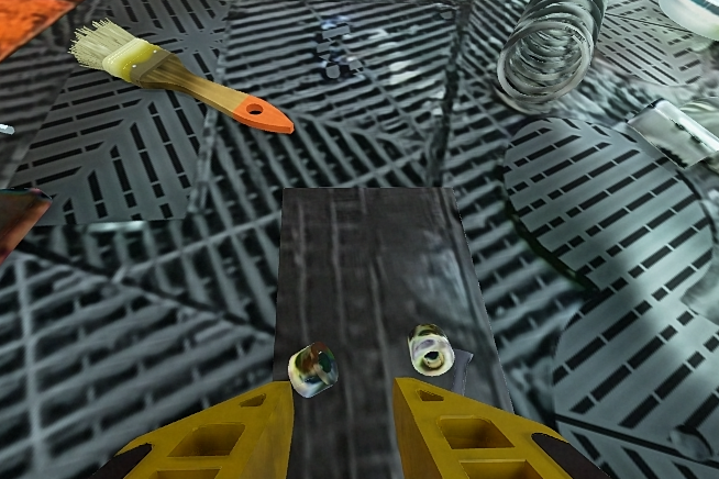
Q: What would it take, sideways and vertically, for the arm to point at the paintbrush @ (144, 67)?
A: left: 5.4 inches, up: 4.5 inches
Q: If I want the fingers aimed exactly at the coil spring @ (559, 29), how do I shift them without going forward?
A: right: 5.5 inches, up: 5.2 inches
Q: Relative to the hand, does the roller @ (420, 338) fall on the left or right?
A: right
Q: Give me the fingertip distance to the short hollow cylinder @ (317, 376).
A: 1.3 inches
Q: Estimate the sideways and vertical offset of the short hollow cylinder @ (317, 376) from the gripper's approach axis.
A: left: 0.4 inches, down: 0.7 inches
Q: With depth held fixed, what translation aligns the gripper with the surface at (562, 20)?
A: right: 5.6 inches, up: 5.5 inches
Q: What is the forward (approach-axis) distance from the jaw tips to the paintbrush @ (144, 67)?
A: 6.6 inches
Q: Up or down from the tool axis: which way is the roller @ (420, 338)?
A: down
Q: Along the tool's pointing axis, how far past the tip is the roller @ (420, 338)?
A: 1.6 inches
